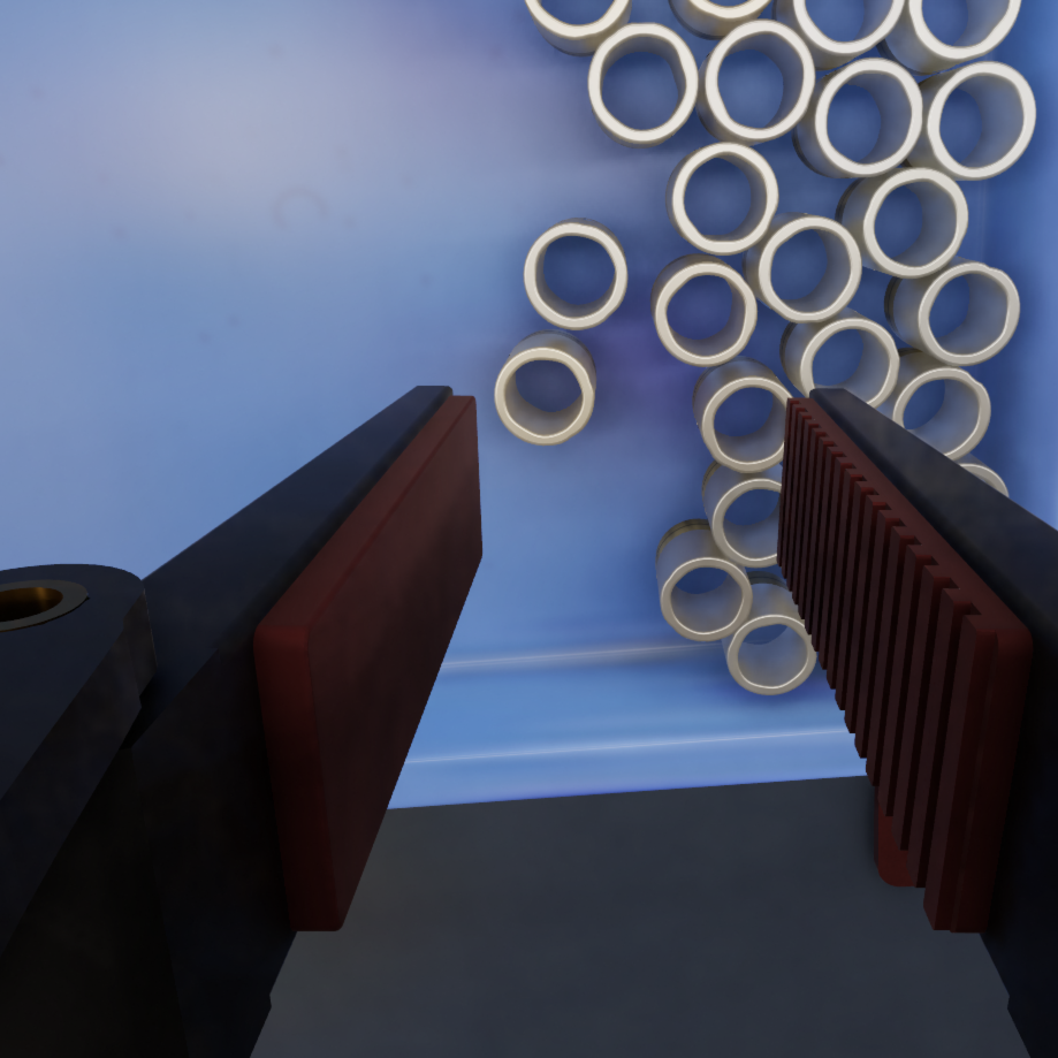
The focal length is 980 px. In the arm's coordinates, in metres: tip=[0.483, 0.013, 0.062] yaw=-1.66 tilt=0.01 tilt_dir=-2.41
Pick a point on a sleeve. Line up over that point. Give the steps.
Sleeve: pixel (891, 85)
Going straight down, the gripper lands at: (621, 329)
Error right in the picture: about 0.056 m
Error up in the picture: about 0.054 m
Picture right, in the arm's axes = (cos(yaw), sin(yaw)) = (cos(-1.66), sin(-1.66)) = (-0.089, -0.996)
Picture up, in the arm's axes = (-sin(yaw), cos(yaw)) = (0.996, -0.089)
Move = error right * picture right + error up * picture up = 0.056 * (-0.089, -0.996) + 0.054 * (0.996, -0.089) = (0.049, -0.061) m
New position = tip + move = (0.483, 0.013) + (0.049, -0.061) = (0.532, -0.048) m
Length of the move = sqrt(0.049^2 + (-0.061)^2) = 0.078 m
Lined up before moving (within 0.02 m)? 0.078 >= 0.02, so no
